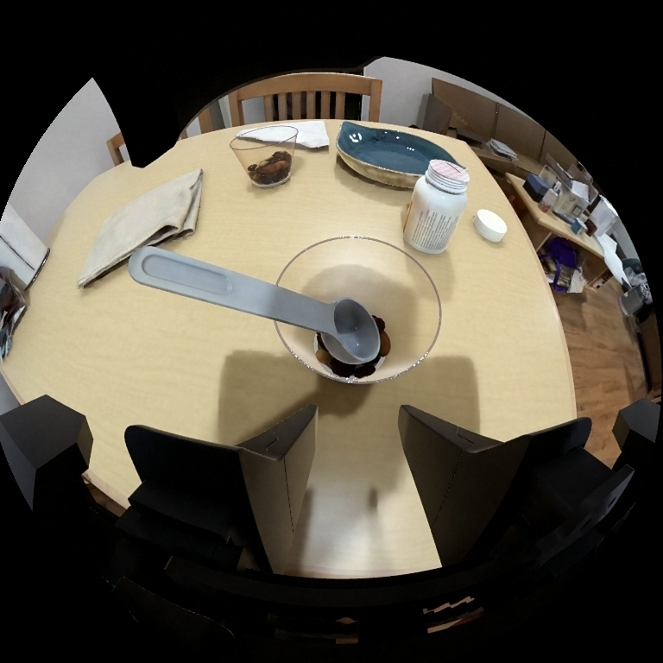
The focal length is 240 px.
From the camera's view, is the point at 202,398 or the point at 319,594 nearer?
the point at 319,594

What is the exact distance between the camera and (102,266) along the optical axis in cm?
20.6

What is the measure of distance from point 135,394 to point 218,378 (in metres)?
0.09

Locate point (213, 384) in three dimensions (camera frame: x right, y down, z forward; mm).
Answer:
(-92, 41, 169)

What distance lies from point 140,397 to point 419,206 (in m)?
0.30

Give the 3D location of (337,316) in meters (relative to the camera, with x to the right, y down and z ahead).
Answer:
(0.004, -0.010, 0.166)

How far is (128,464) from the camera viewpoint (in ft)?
0.44

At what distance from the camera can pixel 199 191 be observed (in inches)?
10.95

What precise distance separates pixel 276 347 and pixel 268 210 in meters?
0.17

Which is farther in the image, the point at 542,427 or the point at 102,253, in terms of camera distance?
the point at 102,253

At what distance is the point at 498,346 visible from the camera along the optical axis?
180mm

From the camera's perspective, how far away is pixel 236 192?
0.27 m

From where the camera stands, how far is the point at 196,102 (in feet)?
0.03

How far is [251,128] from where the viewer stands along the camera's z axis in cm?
41.0

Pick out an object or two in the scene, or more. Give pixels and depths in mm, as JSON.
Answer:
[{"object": "grey spoon", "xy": [192, 276], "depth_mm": 88}, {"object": "clear cup", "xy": [271, 142], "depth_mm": 262}, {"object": "white bottle", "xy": [421, 231], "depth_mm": 200}, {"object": "blue bowl", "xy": [365, 148], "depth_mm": 307}, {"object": "beige folded cloth", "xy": [129, 226], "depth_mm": 242}]

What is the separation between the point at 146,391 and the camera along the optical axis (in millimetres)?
164

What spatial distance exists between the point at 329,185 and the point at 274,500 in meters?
0.32

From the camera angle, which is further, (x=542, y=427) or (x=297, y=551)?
(x=542, y=427)
